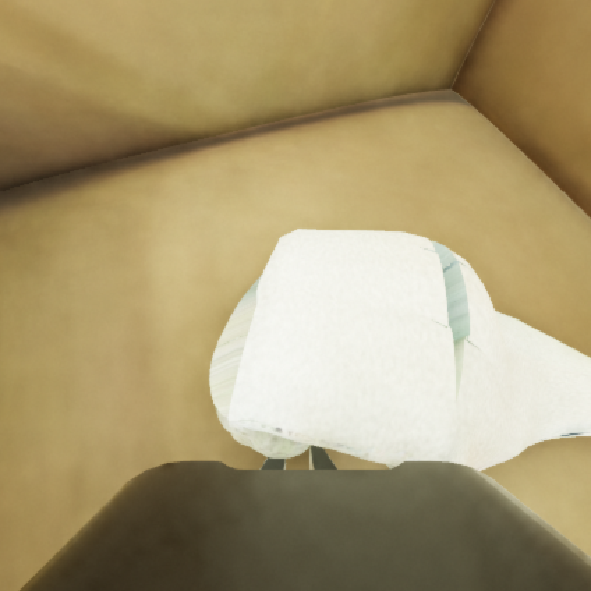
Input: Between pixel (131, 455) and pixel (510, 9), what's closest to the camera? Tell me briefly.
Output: Pixel (131, 455), it seems.
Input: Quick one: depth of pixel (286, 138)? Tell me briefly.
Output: Its depth is about 0.271 metres.
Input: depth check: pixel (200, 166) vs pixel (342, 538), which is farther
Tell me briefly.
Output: That would be pixel (200, 166).
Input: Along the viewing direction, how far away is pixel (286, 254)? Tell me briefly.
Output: I'd say 0.118 metres.
